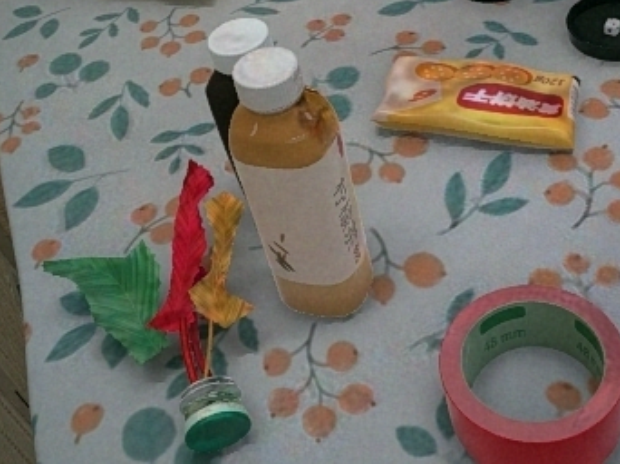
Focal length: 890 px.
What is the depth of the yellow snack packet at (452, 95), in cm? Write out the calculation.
Actual size ≈ 15.1 cm
Edge pixels: (384, 87), (576, 112)
Size in pixels = √((576 - 384)² + (112 - 87)²) = 194 px
Depth = focal length × actual size / size in pixels = 890 × 15.1 / 194 = 69.3 cm
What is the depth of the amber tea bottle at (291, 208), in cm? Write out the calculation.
Actual size ≈ 6.3 cm
Edge pixels: (254, 218), (355, 193)
Size in pixels = √((355 - 254)² + (218 - 193)²) = 104 px
Depth = focal length × actual size / size in pixels = 890 × 6.3 / 104 = 53.9 cm
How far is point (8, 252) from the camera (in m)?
1.702
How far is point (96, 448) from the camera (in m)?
0.548
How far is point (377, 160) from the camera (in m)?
0.692
